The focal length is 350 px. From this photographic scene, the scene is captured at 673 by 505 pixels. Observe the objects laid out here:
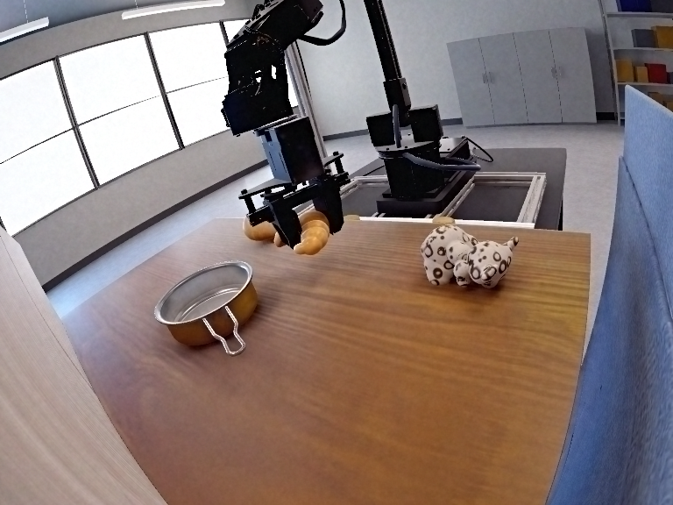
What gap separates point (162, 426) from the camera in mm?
197

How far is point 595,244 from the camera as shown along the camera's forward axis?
4.425 ft

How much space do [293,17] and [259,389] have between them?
0.286 m

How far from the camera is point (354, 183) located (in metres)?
0.734

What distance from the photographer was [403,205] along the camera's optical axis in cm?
49.8

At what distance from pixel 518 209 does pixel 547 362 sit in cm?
35.3

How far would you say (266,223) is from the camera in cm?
42.5

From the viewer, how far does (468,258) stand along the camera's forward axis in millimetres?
233

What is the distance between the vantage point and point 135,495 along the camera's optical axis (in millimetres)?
102

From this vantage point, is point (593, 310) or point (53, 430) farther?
point (593, 310)

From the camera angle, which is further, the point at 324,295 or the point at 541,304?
the point at 324,295

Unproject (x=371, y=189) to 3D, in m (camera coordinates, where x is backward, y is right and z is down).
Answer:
(-0.717, 0.072, -0.130)

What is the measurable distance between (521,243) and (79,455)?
1.077 ft

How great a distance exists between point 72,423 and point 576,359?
0.250 metres

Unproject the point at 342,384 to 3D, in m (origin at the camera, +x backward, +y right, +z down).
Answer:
(-0.201, 0.003, 0.079)

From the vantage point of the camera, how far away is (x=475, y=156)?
0.736m

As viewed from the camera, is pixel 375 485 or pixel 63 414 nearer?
pixel 63 414
